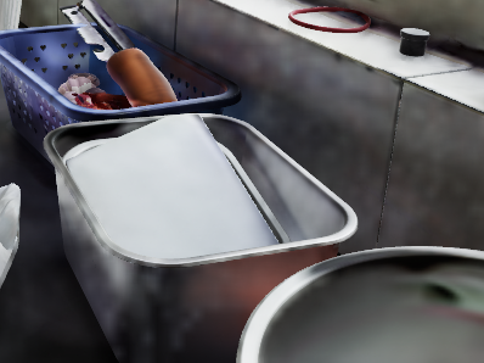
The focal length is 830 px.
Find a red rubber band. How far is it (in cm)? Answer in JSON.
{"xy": [293, 20], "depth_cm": 42.2}
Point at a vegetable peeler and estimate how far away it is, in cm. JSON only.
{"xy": [129, 77], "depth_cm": 47.1}
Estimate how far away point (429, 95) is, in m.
0.337
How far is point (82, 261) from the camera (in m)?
0.337
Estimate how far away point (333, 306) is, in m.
0.255
